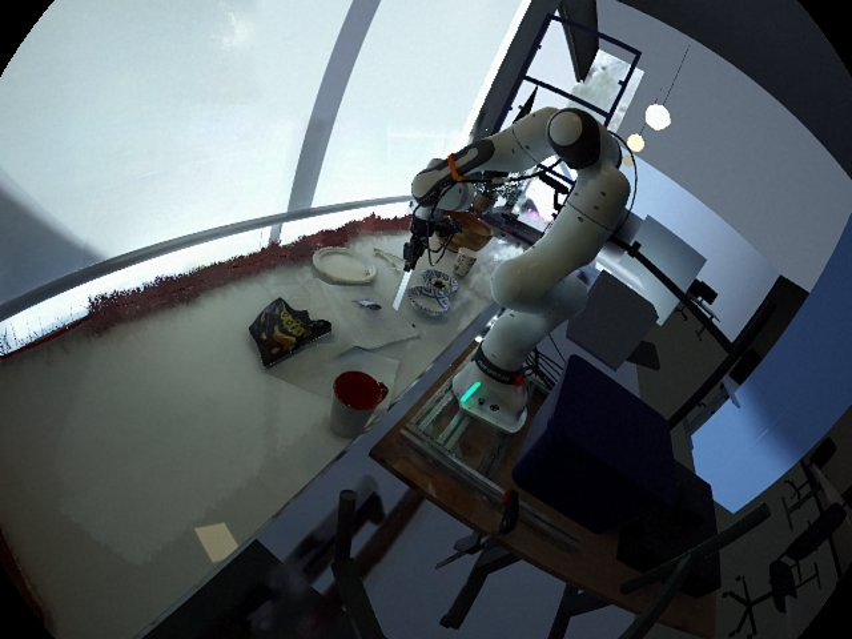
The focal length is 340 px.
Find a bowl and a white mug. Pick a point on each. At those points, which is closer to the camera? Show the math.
Bowl: at (421, 301), depth ≈ 110.5 cm
White mug: at (349, 420), depth ≈ 56.6 cm
Depths: 56.6 < 110.5
Closer to the camera: white mug
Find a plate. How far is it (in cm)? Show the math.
Location: (350, 268)
Edge pixels: (312, 255), (377, 274)
Apparent size = √((377 − 312)² + (274 − 255)²) = 68 px
Physical size ≈ 22.3 cm
Depth = focal length × physical size ÷ apparent size = 340 × 22.3 ÷ 68 = 111.5 cm
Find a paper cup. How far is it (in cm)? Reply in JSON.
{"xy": [462, 264], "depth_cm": 130.5}
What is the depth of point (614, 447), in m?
0.617
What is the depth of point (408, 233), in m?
1.544
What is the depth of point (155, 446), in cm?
41.9
